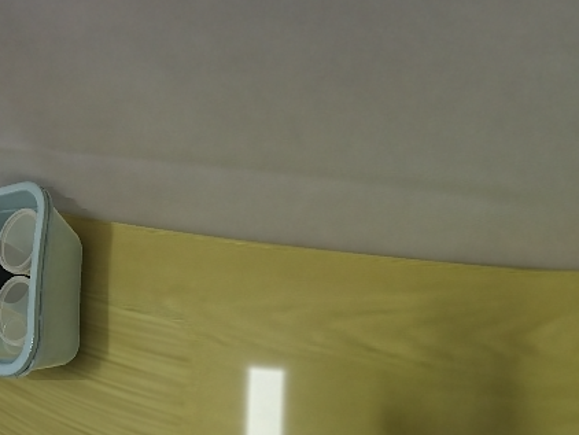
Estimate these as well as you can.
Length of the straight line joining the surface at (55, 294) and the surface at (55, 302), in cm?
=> Somewhere around 0.7 centimetres.
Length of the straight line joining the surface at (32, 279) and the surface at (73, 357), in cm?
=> Somewhere around 9.3 centimetres.
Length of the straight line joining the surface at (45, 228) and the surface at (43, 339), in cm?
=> Somewhere around 8.4 centimetres.
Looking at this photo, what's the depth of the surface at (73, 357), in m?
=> Close to 0.318 metres.
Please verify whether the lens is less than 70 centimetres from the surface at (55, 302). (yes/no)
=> yes
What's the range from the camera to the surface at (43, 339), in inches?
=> 10.1 inches, roughly.
